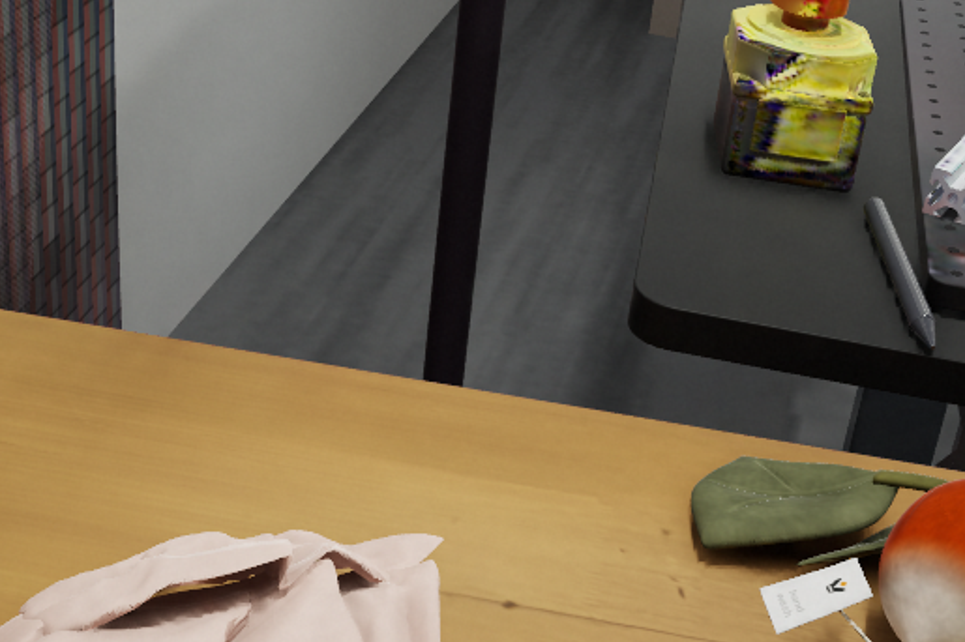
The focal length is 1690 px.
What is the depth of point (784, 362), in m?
0.75
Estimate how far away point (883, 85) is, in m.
1.02
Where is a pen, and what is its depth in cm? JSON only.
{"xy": [902, 268], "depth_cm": 78.1}
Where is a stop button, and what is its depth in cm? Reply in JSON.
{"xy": [799, 81], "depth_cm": 84.5}
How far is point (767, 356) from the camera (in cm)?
74.9
